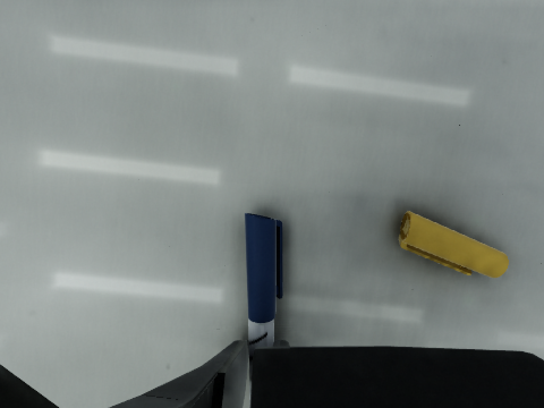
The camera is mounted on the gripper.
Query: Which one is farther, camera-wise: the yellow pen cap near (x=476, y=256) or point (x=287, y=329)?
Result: point (x=287, y=329)
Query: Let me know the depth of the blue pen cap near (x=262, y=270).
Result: The camera is 110 millimeters from the blue pen cap near (x=262, y=270).
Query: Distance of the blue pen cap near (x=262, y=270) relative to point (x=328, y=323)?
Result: Around 41 millimeters, point to point.
